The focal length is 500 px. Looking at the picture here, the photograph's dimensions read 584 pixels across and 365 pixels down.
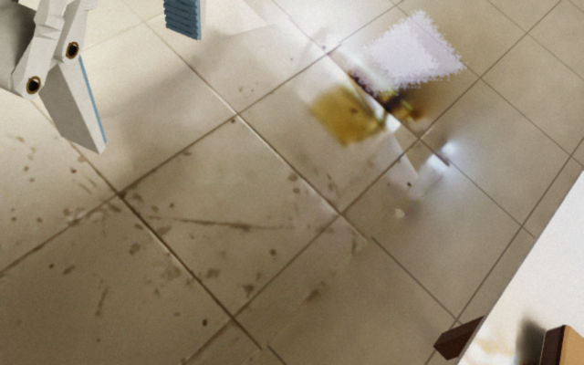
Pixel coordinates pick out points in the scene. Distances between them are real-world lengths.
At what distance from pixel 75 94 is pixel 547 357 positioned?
39.6cm

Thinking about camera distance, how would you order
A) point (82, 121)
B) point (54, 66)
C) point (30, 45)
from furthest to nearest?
point (82, 121) → point (54, 66) → point (30, 45)

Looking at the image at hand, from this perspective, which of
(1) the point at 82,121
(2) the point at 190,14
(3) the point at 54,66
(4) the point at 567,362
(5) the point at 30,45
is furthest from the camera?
(4) the point at 567,362

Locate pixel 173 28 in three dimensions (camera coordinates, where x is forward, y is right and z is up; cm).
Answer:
(26.2, -6.2, 8.0)

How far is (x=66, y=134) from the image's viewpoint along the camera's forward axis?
21.6 cm

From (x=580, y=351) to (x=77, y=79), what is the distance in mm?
409

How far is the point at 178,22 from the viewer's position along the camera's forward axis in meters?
0.258

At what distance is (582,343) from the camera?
399mm

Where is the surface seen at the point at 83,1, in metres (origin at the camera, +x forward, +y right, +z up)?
(0.160, -0.067, 0.058)

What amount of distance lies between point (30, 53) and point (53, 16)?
0.042 ft

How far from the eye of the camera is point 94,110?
20.1cm

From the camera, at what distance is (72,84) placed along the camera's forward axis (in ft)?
0.591

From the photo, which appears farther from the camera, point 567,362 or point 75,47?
point 567,362

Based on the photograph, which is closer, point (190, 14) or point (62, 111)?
point (62, 111)

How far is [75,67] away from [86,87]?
1.2 centimetres

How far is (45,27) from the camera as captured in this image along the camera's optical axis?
15.1 cm

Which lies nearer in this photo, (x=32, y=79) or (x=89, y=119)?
(x=32, y=79)

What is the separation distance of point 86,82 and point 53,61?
24 mm

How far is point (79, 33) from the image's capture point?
16.4 centimetres

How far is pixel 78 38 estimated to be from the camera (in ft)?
0.541

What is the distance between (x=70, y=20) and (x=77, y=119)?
50 millimetres

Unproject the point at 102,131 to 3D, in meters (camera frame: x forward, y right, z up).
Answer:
(0.213, -0.081, 0.022)

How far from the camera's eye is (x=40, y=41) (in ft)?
0.497
